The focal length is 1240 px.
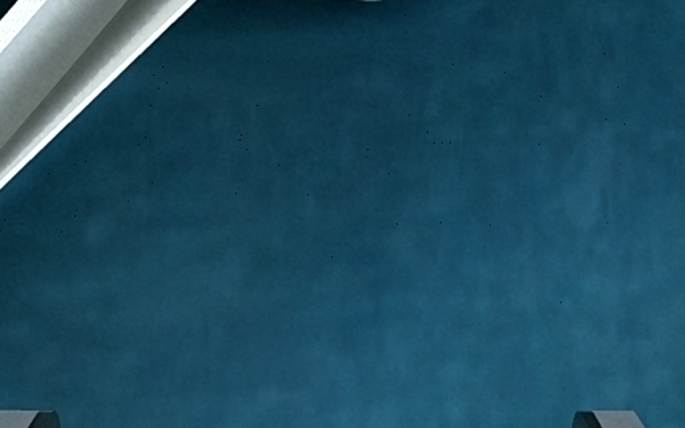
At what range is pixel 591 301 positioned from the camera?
409mm

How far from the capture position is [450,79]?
0.405m

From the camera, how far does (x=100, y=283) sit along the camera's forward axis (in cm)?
36.2

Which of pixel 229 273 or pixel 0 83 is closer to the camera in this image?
pixel 0 83

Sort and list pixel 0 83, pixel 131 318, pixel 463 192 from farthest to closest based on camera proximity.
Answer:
1. pixel 463 192
2. pixel 131 318
3. pixel 0 83

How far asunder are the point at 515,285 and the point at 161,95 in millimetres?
128

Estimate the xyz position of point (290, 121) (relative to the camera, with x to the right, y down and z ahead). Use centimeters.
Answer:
(-1.6, -2.9, 38.7)

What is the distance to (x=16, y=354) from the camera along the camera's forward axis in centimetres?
35.2

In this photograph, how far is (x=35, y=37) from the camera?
0.732ft

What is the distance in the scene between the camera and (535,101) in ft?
1.355

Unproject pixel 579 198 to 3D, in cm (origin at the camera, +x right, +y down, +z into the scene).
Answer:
(7.9, -0.5, 41.3)

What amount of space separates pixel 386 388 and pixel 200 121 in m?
0.100

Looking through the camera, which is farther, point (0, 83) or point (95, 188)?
point (95, 188)

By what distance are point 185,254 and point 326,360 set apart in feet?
0.177

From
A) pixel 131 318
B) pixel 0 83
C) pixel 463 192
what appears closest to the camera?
pixel 0 83

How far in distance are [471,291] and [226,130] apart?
0.306 ft

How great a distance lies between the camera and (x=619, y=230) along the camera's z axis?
1.363 feet

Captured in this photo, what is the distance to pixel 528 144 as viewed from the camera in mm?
410

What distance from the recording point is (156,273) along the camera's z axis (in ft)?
1.204

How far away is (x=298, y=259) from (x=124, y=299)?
55 mm

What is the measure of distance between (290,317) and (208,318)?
26mm

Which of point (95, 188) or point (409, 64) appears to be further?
point (409, 64)

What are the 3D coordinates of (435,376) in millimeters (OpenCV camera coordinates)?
(29, 51, 388)
